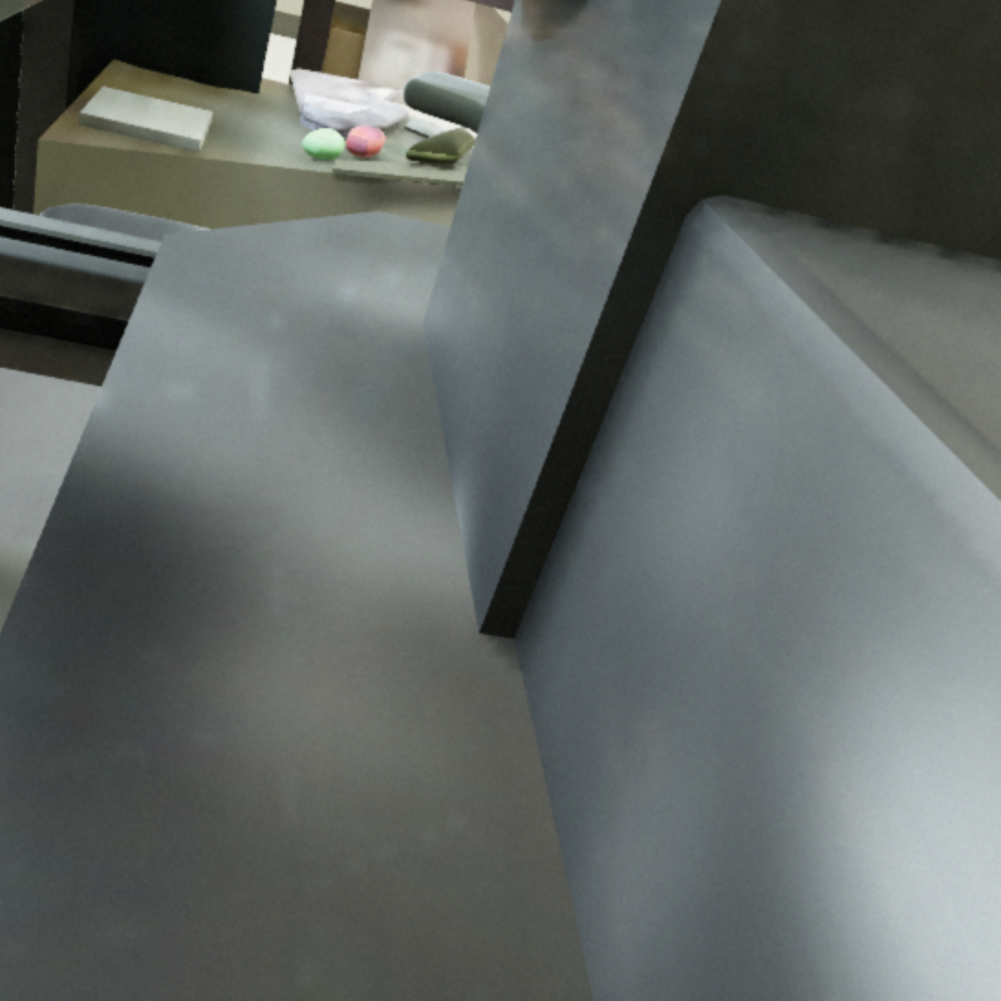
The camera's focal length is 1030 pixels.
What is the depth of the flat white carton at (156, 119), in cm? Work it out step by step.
True size ≈ 11.2 cm
Edges: (86, 104), (206, 131)
Size in pixels = √((206 - 86)² + (131 - 104)²) = 123 px
Distance from the camera = focal length · true size / size in pixels = 1030 · 11.2 / 123 = 93.8 cm
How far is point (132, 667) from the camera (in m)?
0.079
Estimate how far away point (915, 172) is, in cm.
7.1
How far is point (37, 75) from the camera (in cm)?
106.7
